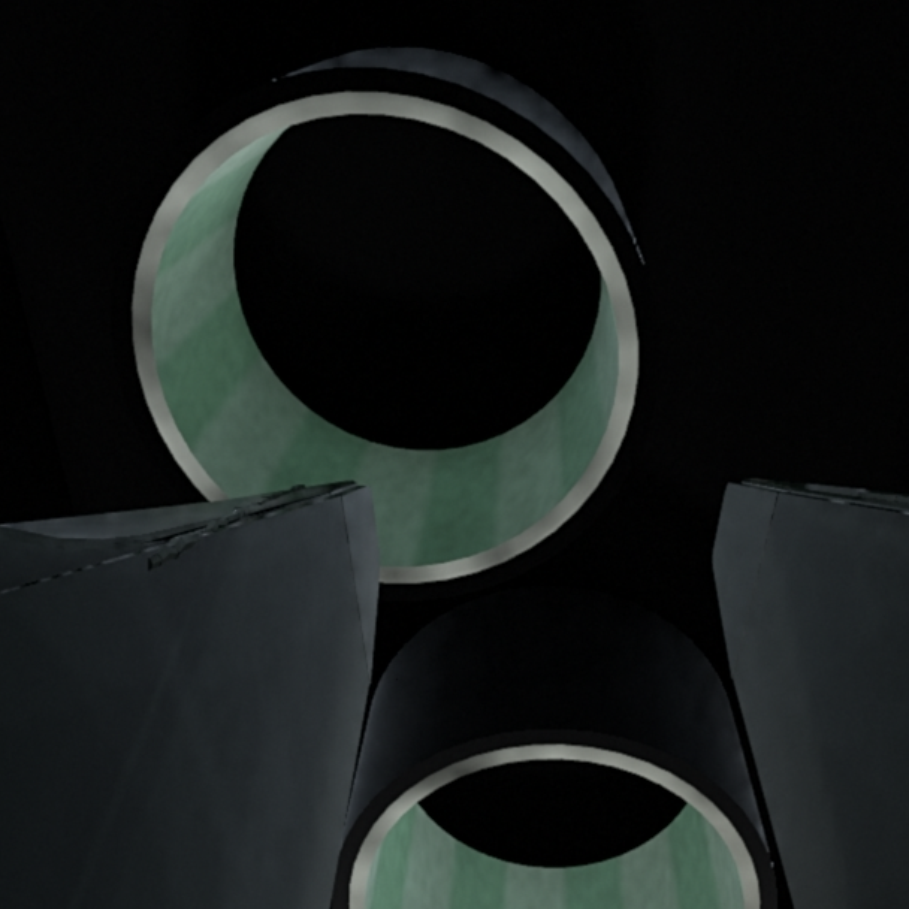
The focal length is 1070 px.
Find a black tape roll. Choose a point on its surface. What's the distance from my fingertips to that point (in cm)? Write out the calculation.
Where the fingertips would meet: pixel (546, 466), depth ≈ 10.3 cm
Black tape roll: pixel (429, 535), depth ≈ 19.0 cm
Ahead = object depth − fingertip depth = 19.0 − 10.3 = 8.7 cm
Right of the fingertips ≈ -1.8 cm
Down from the fingertips ≈ 1.8 cm
Straight-line distance = √(ahead² + right² + down²) = √(8.7² + (-1.8)² + 1.8²) = 9.1 cm
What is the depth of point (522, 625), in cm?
22.3
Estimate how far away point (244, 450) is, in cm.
19.1
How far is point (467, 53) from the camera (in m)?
0.198
